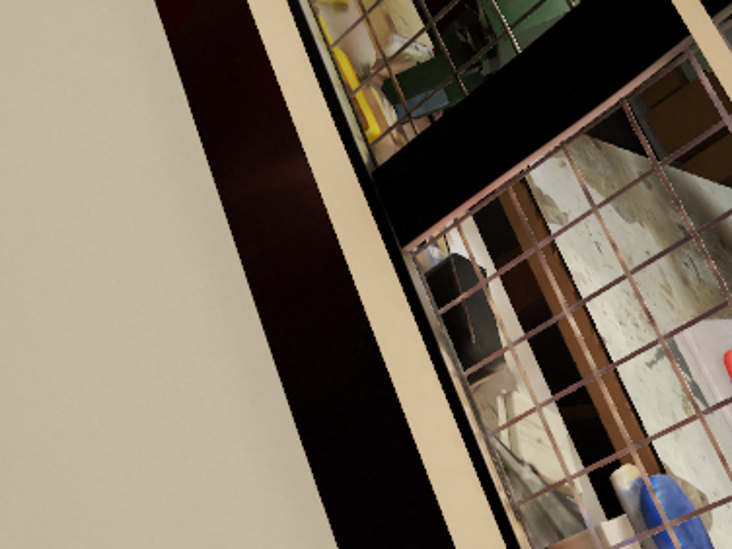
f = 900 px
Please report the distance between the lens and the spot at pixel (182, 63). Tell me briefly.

1174mm.

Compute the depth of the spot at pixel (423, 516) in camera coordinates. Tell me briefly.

876mm.

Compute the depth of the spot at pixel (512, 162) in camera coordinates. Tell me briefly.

Around 627mm.

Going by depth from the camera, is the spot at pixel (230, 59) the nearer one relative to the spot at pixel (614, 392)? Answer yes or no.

No.

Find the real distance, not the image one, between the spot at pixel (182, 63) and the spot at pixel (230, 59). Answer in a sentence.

I get 96mm.

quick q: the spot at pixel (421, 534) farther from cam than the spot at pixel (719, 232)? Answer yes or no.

No.

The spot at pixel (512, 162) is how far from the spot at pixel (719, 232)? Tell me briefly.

Just about 667mm.

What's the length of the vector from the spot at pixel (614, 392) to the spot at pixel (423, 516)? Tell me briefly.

approx 239mm

